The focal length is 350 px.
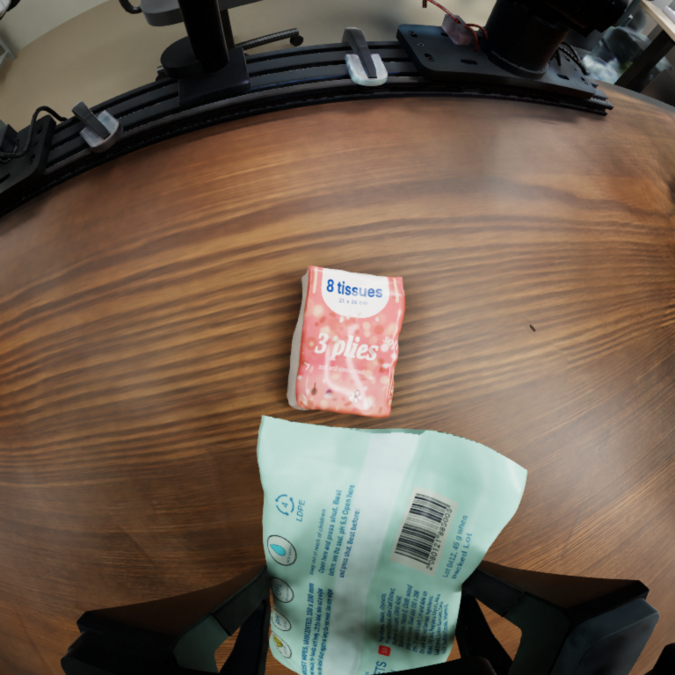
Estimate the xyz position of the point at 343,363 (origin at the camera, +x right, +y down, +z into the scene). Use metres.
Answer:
(0.003, 0.013, 0.172)

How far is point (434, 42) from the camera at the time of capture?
0.658 ft

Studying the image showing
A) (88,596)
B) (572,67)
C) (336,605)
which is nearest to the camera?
(336,605)

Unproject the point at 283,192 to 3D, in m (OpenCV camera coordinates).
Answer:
(-0.035, -0.094, 0.209)

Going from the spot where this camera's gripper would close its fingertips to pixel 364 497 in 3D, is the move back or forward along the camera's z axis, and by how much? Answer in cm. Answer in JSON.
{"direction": "back", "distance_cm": 1.9}

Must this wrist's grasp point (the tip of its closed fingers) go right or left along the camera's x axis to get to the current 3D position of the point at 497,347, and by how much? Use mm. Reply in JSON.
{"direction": "right", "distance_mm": 92}

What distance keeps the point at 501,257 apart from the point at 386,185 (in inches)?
3.59

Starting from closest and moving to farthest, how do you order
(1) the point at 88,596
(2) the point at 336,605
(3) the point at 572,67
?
(2) the point at 336,605, (1) the point at 88,596, (3) the point at 572,67

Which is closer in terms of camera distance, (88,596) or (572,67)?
(88,596)

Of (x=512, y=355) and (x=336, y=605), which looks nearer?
(x=336, y=605)

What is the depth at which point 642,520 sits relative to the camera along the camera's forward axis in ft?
0.625

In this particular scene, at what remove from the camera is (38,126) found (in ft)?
0.575

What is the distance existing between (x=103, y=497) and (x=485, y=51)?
17.44 inches

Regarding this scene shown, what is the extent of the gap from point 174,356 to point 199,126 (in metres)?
0.169

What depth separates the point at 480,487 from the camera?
7.7cm

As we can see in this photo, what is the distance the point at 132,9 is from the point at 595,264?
1.379 meters

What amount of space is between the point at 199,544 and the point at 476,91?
0.400m

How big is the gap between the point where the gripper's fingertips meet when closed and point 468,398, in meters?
0.127

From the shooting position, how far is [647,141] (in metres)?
0.254

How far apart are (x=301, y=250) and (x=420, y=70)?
17.0cm

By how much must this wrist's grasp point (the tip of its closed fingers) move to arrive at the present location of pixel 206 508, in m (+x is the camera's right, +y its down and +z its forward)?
(-0.086, 0.013, 0.074)

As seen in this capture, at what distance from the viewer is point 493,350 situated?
0.665 ft

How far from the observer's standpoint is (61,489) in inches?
6.76

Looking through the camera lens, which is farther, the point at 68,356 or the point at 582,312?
the point at 582,312

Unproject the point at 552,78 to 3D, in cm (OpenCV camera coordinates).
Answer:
(19.3, -23.2, 20.6)

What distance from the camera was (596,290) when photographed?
21.5cm

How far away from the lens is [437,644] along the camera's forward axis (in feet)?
0.263
